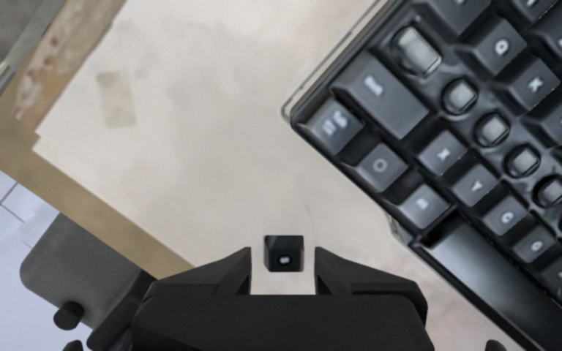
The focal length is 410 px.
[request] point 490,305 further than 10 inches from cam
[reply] no
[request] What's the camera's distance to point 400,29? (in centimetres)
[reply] approximately 14.4 centimetres
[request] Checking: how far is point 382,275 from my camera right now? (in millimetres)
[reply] approximately 119 millimetres
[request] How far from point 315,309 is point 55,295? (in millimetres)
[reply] approximately 717 millimetres
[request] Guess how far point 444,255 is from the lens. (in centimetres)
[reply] approximately 16.7 centimetres
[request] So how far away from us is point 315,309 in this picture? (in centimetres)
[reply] approximately 10.1 centimetres
